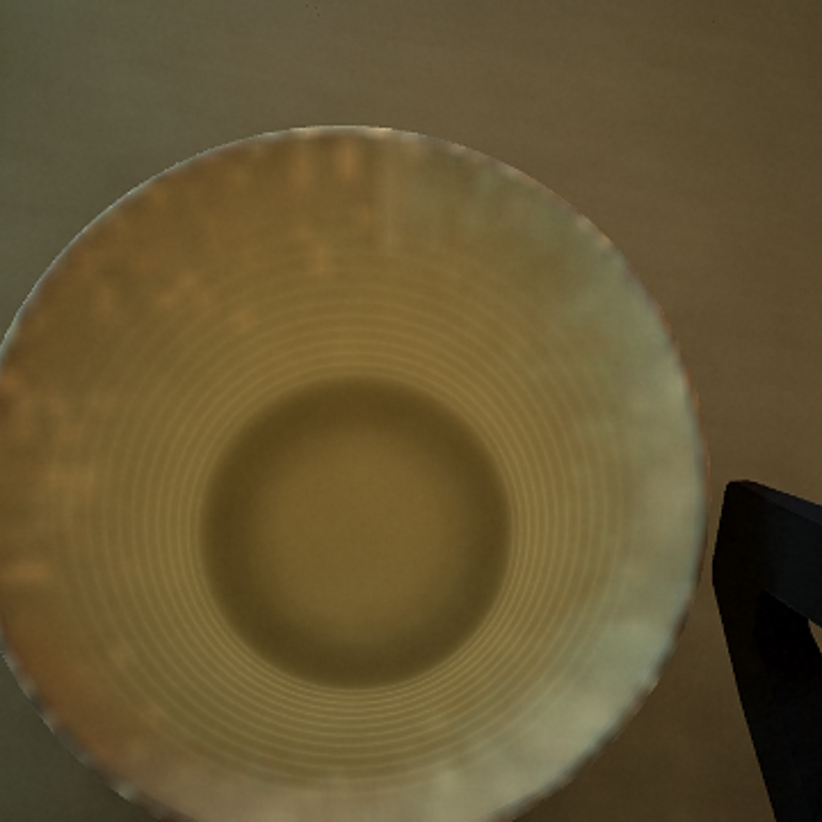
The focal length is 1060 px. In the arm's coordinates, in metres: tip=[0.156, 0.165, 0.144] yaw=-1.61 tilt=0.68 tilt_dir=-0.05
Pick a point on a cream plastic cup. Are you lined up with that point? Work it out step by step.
Cream plastic cup: pixel (375, 444)
Where the gripper would land, going straight down: (360, 555)
Error right in the picture ≈ 0.003 m
Error up in the picture ≈ 0.020 m
Picture right, in the arm's axes = (cos(yaw), sin(yaw)) = (cos(-1.61), sin(-1.61)) = (-0.039, -0.999)
Picture up, in the arm's axes = (-sin(yaw), cos(yaw)) = (0.999, -0.039)
Move = error right × picture right + error up × picture up = 0.003 × (-0.039, -0.999) + 0.020 × (0.999, -0.039) = (0.020, -0.004) m
Target = tip + move = (0.156, 0.165) + (0.020, -0.004) = (0.176, 0.161) m
Distance to move = √(0.020² + (-0.004)²) = 0.02040 m
Lined up (within 0.02 m)? 0.02040 ≥ 0.02, so no
